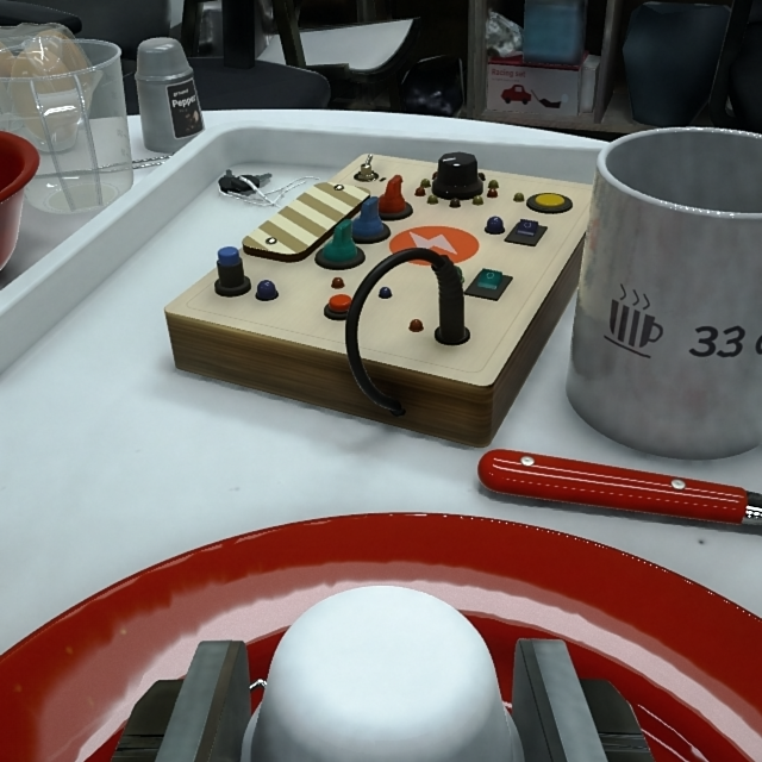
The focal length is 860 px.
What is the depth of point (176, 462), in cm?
31.9
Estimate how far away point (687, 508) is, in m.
0.28
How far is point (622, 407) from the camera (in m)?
0.31
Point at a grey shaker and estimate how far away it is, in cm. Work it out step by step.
Pixel: (155, 60)
Edges: (138, 98), (196, 91)
Apparent size = √((196 - 138)² + (98 - 91)²) = 58 px
Physical size ≈ 3.9 cm
Distance from the camera = focal length · physical size / apparent size = 860 · 3.9 / 58 = 57.8 cm
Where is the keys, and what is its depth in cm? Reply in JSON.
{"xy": [231, 180], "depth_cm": 52.4}
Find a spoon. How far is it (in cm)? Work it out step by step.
Pixel: (569, 486)
Edges: (617, 509), (623, 468)
Apparent size = √((623 - 617)² + (509 - 468)²) = 41 px
Physical size ≈ 1.5 cm
Distance from the camera = focal length · physical size / apparent size = 860 · 1.5 / 41 = 31.5 cm
